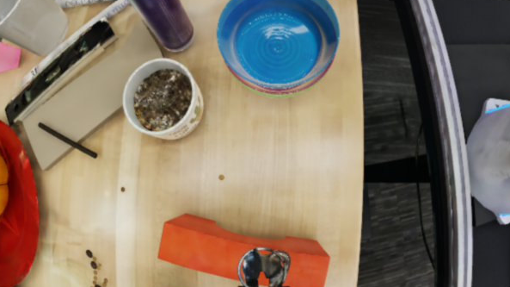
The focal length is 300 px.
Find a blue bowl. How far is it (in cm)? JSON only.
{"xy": [261, 21], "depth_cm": 32.9}
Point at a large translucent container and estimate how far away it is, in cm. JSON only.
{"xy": [39, 23], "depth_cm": 30.0}
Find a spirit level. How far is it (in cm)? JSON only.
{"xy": [78, 57], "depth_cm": 34.0}
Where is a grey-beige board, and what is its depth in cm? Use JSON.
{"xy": [101, 103], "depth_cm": 32.9}
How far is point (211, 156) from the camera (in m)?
0.33
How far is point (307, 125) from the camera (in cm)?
33.8
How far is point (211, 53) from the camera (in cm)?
35.8
